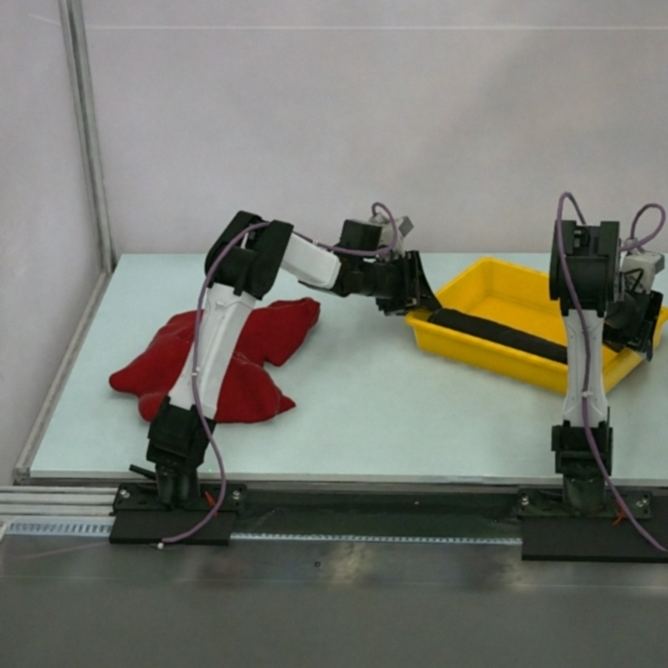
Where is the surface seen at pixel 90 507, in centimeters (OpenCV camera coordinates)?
(-37.3, 26.6, 322.6)

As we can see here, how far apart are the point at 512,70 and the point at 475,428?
0.679 metres

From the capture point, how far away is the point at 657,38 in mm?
3571

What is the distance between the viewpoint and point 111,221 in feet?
12.749

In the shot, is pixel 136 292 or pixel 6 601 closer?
pixel 6 601

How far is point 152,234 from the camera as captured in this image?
12.761 ft

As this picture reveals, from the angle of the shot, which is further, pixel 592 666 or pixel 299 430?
pixel 299 430

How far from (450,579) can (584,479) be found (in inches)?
9.84

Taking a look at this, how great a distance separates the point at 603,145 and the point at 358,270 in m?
0.554

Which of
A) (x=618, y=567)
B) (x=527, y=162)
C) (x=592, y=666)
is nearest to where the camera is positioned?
(x=592, y=666)

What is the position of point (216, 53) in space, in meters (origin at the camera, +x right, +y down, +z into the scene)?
(-0.206, -0.491, 3.685)

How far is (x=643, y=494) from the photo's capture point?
312.5cm

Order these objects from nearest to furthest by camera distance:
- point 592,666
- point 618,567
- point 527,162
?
point 592,666 < point 618,567 < point 527,162

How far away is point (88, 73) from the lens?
3687 millimetres

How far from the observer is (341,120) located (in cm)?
372.3

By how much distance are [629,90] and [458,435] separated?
0.725 m

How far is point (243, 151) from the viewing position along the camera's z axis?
3778 mm

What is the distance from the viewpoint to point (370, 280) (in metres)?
3.452

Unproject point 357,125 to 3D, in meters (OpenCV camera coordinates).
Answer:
(0.042, -0.369, 3.724)

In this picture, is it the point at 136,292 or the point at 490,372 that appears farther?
the point at 136,292

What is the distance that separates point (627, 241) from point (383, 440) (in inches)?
19.70

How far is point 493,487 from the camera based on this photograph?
3255 mm

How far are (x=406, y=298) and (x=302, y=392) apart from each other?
0.234 m
